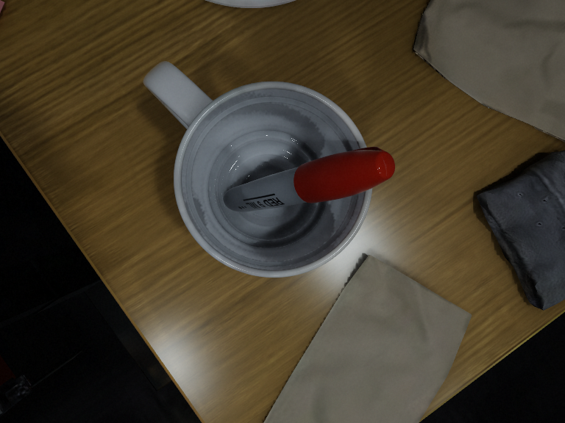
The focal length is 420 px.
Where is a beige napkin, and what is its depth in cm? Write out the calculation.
Location: (373, 357)
Opposite edges: (314, 336), (429, 405)
Size in pixels = sqrt((429 - 314)**2 + (405 - 336)**2) = 134 px
Real size ~ 10.2 cm
Distance = focal length * real size / size in pixels = 420 * 10.2 / 134 = 32.0 cm
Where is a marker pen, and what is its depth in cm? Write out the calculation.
Location: (257, 192)
Opposite edges: (259, 178), (266, 209)
Size in pixels = sqrt((266 - 259)**2 + (209 - 178)**2) = 32 px
Real size ~ 1.9 cm
Distance = focal length * real size / size in pixels = 420 * 1.9 / 32 = 24.9 cm
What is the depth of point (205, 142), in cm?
20.6
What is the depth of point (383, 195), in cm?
30.9
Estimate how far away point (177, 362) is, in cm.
29.0
